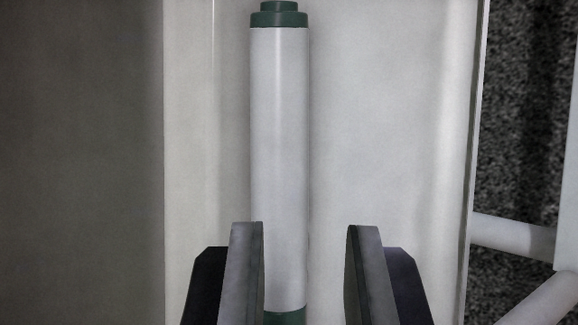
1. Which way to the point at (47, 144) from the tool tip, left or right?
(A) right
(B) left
(B) left
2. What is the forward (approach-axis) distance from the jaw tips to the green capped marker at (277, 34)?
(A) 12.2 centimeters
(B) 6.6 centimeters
(B) 6.6 centimeters
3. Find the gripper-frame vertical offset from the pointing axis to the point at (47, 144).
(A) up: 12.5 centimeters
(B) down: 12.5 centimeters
(B) down: 12.5 centimeters
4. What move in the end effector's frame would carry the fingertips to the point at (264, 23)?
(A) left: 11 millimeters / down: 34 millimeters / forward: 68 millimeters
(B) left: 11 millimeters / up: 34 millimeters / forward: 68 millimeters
(B) left: 11 millimeters / up: 34 millimeters / forward: 68 millimeters
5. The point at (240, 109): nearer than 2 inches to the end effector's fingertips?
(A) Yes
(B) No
(B) No
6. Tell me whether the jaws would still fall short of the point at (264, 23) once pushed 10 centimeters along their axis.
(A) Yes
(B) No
(B) No
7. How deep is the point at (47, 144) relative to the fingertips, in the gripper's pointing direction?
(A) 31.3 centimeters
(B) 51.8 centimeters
(A) 31.3 centimeters
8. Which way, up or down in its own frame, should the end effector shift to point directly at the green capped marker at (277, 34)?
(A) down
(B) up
(B) up
